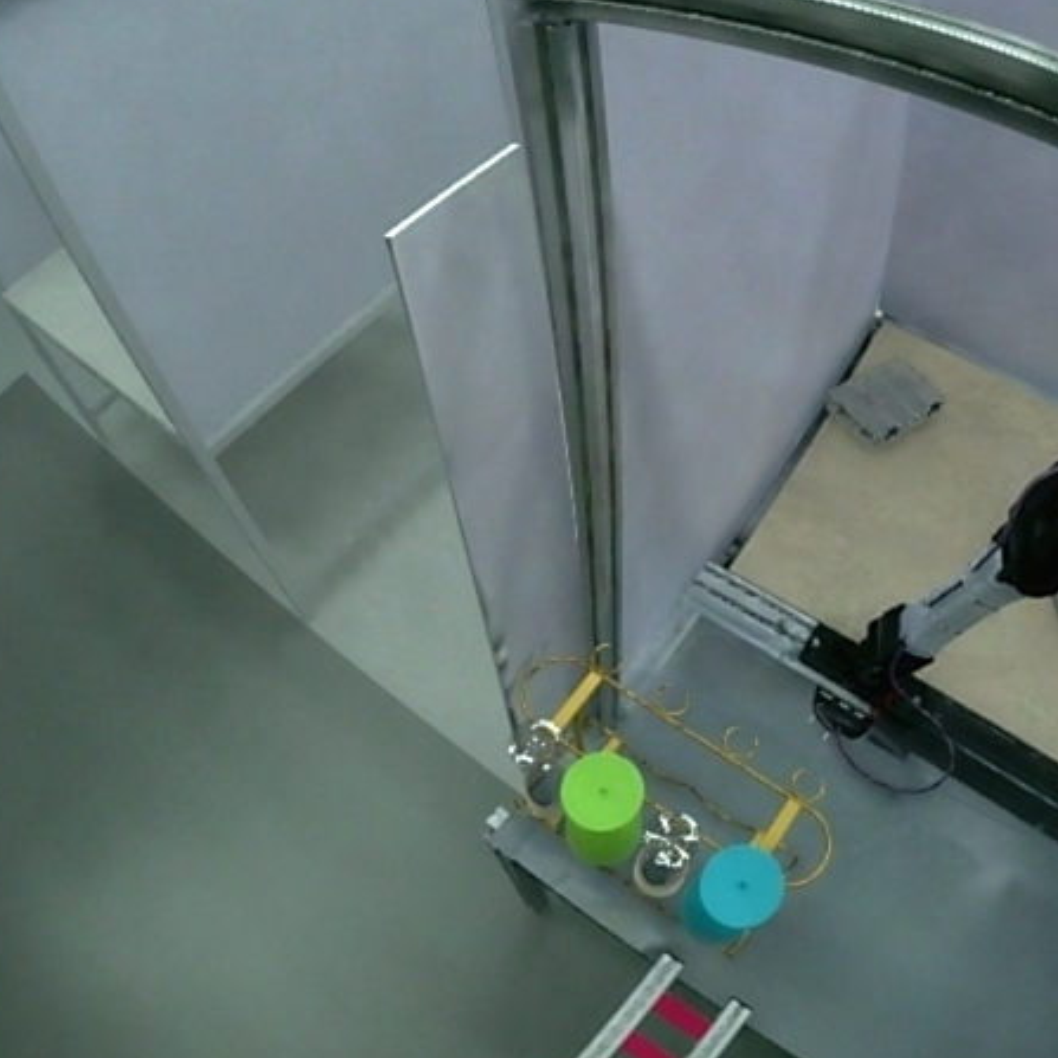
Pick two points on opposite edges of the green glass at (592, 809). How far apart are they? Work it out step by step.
True span ≈ 6.7 cm
Opposite edges: (563, 809), (639, 809)
Span in pixels = 639 − 563 = 76 px
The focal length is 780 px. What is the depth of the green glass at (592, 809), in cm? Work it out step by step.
Distance = focal length × true span ÷ span in pixels = 780 × 6.7 ÷ 76 = 68.8 cm
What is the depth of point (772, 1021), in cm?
75.1
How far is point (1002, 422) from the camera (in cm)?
118.6
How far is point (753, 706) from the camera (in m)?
1.00
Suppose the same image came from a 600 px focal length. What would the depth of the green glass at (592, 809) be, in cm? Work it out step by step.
Distance = focal length × true span ÷ span in pixels = 600 × 6.7 ÷ 76 = 52.9 cm
